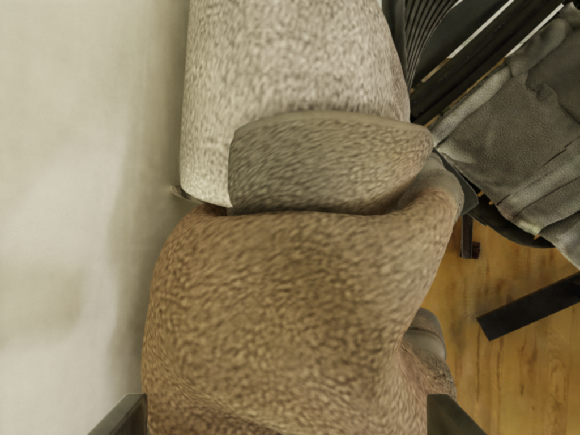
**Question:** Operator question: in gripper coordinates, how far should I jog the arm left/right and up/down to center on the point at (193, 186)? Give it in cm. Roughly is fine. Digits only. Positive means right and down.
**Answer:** (-4, -8)

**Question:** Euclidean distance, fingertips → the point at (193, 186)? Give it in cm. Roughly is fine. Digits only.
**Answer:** 9

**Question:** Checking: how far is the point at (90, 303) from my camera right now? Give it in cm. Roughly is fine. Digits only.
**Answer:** 15

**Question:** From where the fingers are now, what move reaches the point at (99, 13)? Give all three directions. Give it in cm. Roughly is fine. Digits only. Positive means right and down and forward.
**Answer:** (-7, -14, 1)

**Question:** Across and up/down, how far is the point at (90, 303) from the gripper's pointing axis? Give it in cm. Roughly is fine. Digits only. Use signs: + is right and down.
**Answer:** (-8, -3)

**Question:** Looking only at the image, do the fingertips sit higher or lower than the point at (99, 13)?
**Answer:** lower

